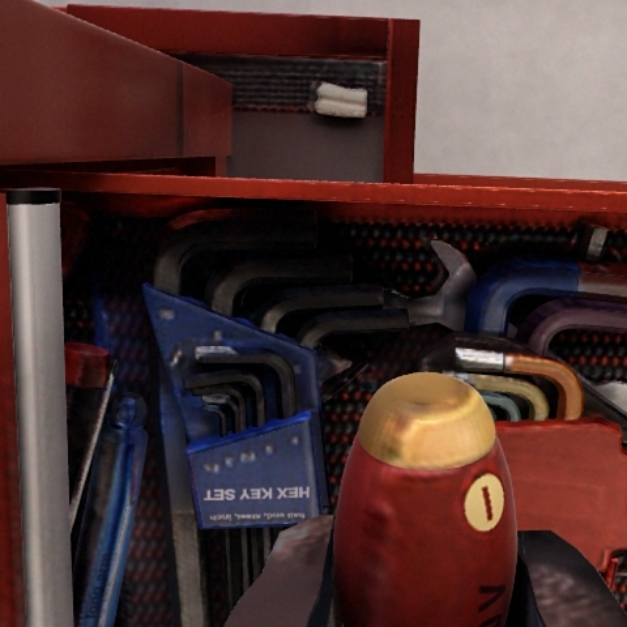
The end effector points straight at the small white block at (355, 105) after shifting two centimetres to the left and seven centimetres up.
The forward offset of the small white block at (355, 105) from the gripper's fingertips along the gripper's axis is twenty centimetres.
